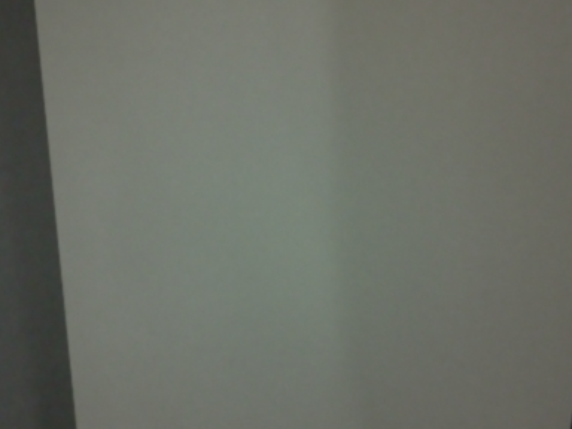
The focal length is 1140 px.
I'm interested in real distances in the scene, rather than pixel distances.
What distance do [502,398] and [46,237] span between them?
0.732 ft

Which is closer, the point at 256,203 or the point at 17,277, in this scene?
the point at 256,203

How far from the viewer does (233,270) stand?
0.380 metres

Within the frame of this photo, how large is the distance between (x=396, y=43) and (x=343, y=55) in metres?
0.018

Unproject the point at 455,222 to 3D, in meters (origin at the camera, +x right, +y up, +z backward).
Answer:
(0.050, -0.002, -0.338)

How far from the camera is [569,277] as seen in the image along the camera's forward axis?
32.4 cm

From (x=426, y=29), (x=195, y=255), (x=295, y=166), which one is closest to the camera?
(x=426, y=29)

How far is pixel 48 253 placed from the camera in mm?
485

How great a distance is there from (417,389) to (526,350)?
1.53 inches

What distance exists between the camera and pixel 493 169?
1.076ft

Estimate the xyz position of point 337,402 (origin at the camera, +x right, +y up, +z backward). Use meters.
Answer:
(0.017, -0.062, -0.372)

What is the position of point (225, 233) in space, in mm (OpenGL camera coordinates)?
(-20, -6, -378)

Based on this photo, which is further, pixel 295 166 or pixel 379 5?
pixel 295 166

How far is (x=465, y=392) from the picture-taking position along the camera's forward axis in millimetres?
348

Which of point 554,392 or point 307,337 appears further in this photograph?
point 307,337

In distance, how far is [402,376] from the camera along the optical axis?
0.358m

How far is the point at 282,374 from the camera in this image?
380 mm

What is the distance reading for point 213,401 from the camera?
39.6 cm

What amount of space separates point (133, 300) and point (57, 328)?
9.9 cm

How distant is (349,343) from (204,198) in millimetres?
68

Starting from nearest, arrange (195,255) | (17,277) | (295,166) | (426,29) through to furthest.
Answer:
(426,29) → (295,166) → (195,255) → (17,277)

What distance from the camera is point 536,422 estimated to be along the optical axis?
339 mm
